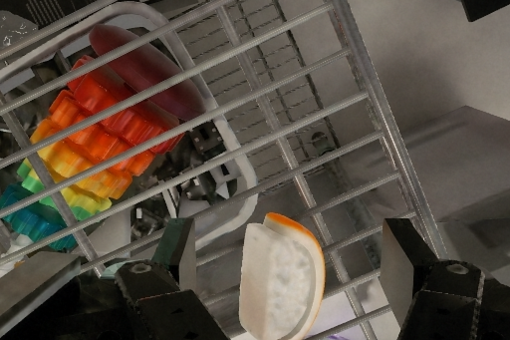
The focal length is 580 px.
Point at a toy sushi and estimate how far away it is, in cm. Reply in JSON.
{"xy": [275, 297], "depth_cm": 24.3}
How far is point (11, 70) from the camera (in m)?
0.684
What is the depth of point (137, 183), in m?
0.762
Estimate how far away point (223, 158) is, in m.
0.255
